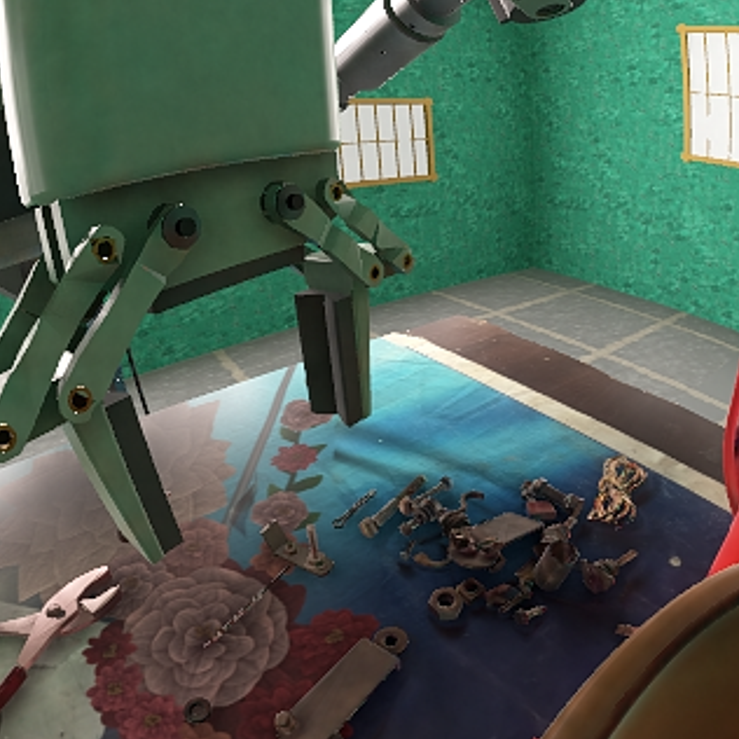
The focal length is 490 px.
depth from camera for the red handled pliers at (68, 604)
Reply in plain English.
From the lens, the red handled pliers at (68, 604) is about 24.0 cm away.
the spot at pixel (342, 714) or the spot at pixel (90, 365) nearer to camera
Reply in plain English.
Looking at the spot at pixel (342, 714) and the spot at pixel (90, 365), the camera sits closer to the spot at pixel (90, 365).
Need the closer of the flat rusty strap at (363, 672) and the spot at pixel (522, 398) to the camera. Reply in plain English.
In this photo, of the flat rusty strap at (363, 672) and the spot at pixel (522, 398), the one closer to the camera is the flat rusty strap at (363, 672).
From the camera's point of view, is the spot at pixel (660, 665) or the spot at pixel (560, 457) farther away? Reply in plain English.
Of the spot at pixel (560, 457) and the spot at pixel (660, 665), the one farther from the camera is the spot at pixel (560, 457).
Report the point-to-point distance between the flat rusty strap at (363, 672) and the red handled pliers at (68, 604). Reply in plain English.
Measured point to point, the flat rusty strap at (363, 672) and the red handled pliers at (68, 604) are 18.9 cm apart.
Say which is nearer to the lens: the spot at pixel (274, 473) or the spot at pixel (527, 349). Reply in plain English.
Of the spot at pixel (274, 473) and the spot at pixel (527, 349), nearest the camera position is the spot at pixel (274, 473).
